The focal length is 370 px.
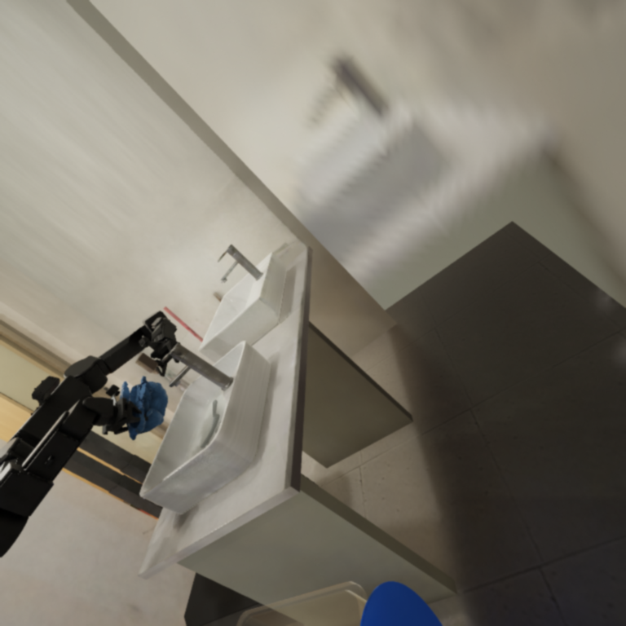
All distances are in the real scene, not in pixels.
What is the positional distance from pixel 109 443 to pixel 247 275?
3.383 ft

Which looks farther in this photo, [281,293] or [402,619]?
[281,293]

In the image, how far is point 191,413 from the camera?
1.415m

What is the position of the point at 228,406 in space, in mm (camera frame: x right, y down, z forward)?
(-241, 267, 1060)

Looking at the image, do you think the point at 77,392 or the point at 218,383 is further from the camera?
the point at 77,392

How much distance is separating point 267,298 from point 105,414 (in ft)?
2.519

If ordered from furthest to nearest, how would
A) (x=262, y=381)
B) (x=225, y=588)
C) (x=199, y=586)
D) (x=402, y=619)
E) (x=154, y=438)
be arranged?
1. (x=154, y=438)
2. (x=199, y=586)
3. (x=225, y=588)
4. (x=262, y=381)
5. (x=402, y=619)

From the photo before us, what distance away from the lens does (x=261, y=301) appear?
1.561 meters

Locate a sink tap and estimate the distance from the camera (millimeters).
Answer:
(246,262), 1748 millimeters

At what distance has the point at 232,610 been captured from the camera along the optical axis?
57.82 inches

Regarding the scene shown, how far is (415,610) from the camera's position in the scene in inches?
38.76

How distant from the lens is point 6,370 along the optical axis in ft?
7.539

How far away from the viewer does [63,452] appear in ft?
3.065

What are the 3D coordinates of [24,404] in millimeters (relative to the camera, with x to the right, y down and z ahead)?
(-1935, 614, 2486)

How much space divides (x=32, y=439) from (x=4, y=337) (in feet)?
4.308

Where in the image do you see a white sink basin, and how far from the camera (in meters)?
(181,487), 1.045 meters

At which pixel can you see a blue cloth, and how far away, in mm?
(156, 402), 1221 mm

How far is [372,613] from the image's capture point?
2.778 ft

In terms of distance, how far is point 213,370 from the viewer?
113.6 centimetres

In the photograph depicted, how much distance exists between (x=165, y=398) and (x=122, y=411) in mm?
200
